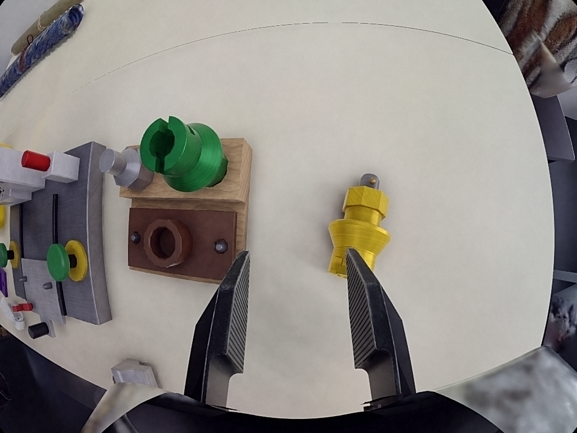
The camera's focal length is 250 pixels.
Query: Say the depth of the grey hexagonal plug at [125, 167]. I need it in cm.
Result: approximately 14.6 cm
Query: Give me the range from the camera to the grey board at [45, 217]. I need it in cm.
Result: approximately 19.2 cm
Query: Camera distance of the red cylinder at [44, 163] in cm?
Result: approximately 14.5 cm
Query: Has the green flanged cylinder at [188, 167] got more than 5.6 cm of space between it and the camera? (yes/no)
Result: yes
